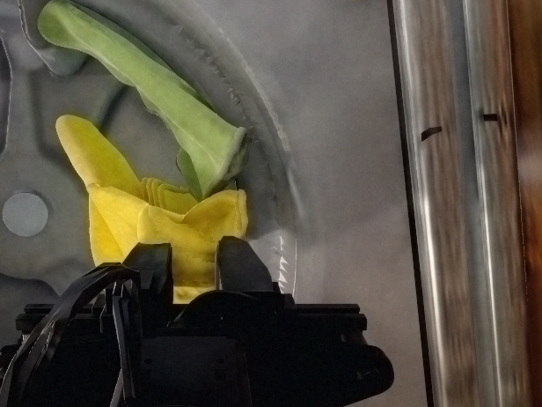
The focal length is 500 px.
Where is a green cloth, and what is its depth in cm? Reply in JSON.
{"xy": [192, 125], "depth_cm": 17.3}
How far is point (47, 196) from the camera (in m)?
0.290
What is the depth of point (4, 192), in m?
0.287
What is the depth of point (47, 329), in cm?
7.9
